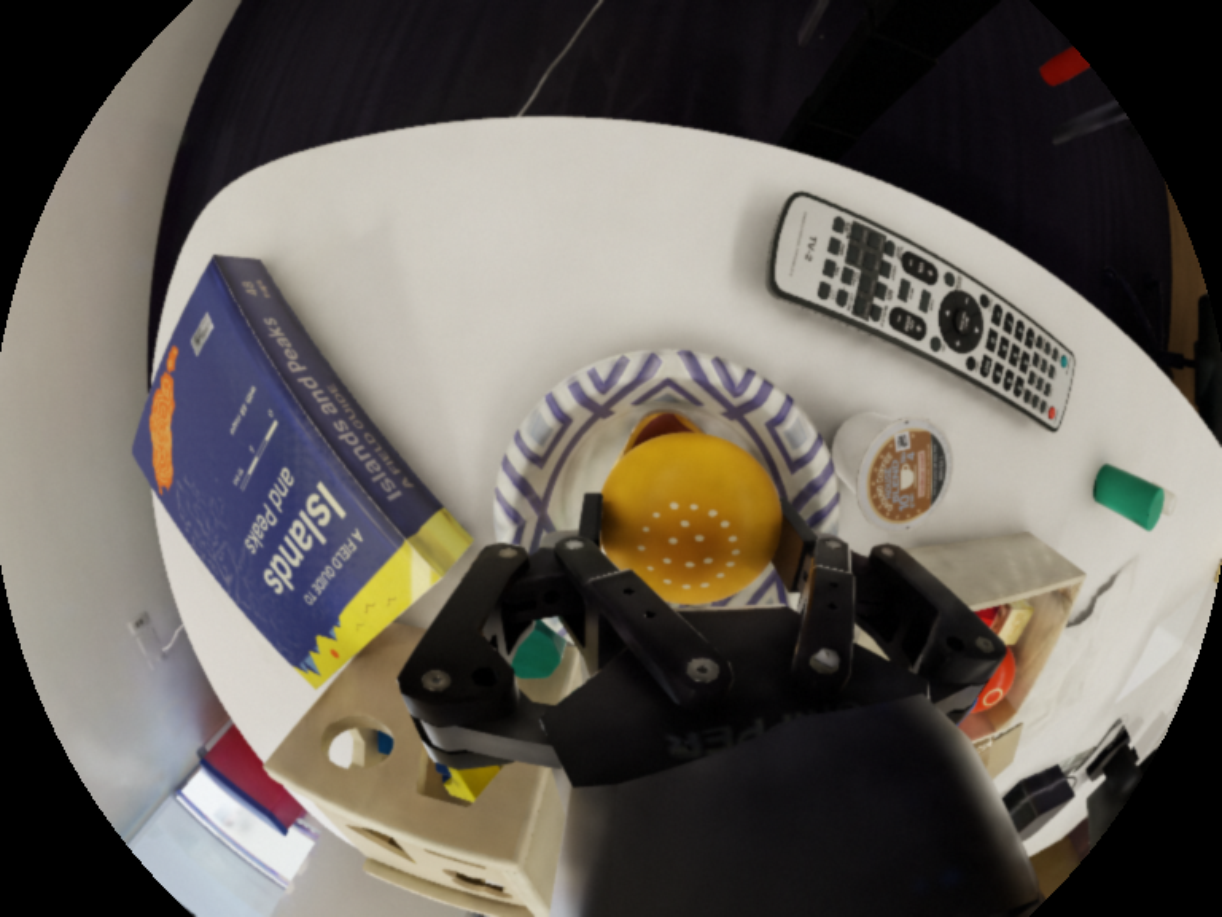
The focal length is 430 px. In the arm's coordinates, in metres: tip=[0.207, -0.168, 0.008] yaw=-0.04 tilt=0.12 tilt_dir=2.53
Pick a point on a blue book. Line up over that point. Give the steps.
Blue book: pixel (236, 413)
Going straight down, the gripper lands at: (682, 495)
Error right in the picture ~ -0.243 m
Error up in the picture ~ 0.035 m
Picture right, in the arm's axes = (cos(yaw), sin(yaw)) = (cos(-0.04), sin(-0.04)) = (0.999, -0.040)
Picture up, in the arm's axes = (-sin(yaw), cos(yaw)) = (0.040, 0.999)
Move = error right * picture right + error up * picture up = -0.243 * (0.999, -0.040) + 0.035 * (0.040, 0.999) = (-0.241, 0.045) m
Target = tip + move = (0.207, -0.168) + (-0.241, 0.045) = (-0.034, -0.123) m
Length of the move = sqrt((-0.241)**2 + 0.045**2) = 0.245 m
Already lined up (within 0.02 m)? 0.245 >= 0.02, so no
